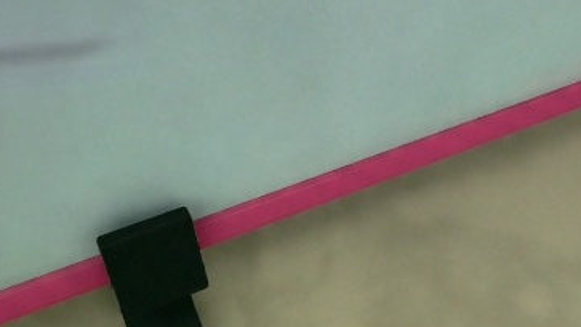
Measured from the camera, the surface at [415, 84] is 13 centimeters away.
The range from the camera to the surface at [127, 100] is 11 centimeters.
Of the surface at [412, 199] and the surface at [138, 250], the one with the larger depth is the surface at [412, 199].
